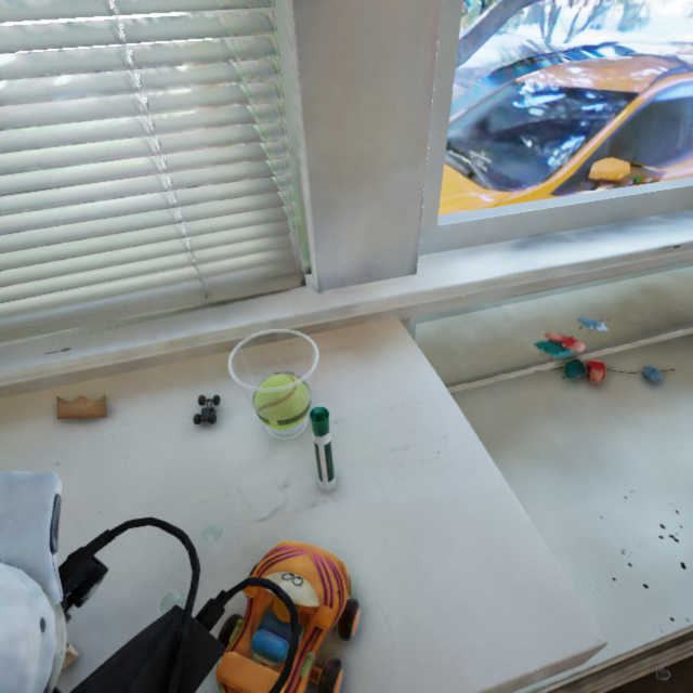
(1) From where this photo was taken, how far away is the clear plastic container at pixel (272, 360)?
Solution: 0.495 m
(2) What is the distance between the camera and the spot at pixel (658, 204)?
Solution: 0.731 m
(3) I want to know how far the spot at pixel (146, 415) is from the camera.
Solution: 0.531 m
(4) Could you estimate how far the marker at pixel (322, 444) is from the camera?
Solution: 0.389 m
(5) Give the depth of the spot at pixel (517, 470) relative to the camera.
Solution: 0.697 m
